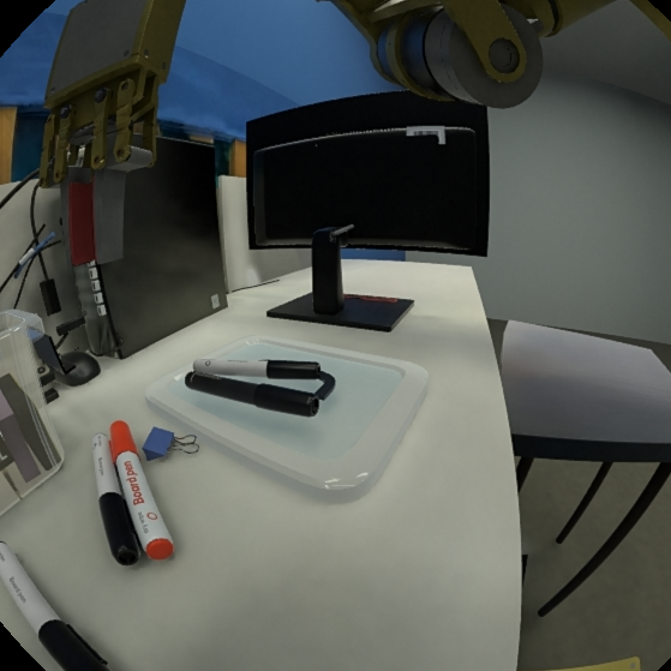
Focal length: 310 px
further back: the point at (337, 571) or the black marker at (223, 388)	black marker at (223, 388)
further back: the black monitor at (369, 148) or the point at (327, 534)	black monitor at (369, 148)
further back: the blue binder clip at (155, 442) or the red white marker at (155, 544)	blue binder clip
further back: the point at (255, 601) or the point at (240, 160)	point at (240, 160)
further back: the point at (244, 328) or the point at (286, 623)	point at (244, 328)
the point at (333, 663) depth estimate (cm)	7.6
